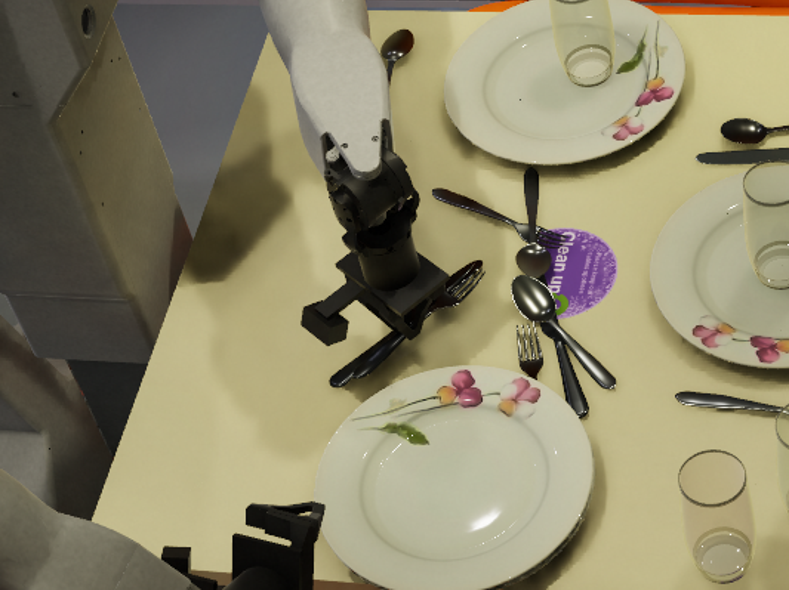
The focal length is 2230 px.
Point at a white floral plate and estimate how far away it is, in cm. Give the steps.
Position in the image: (493, 87)
Opposite edges: (444, 82), (683, 82)
Span in the image = 683 - 444 = 239 px
Physical span ≈ 27.2 cm
Distance = focal length · physical span / span in the image = 2230 · 27.2 / 239 = 253.8 cm
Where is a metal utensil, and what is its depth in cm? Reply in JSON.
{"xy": [446, 299], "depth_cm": 231.9}
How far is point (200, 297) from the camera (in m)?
2.402
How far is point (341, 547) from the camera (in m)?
2.117
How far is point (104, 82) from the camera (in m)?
2.284
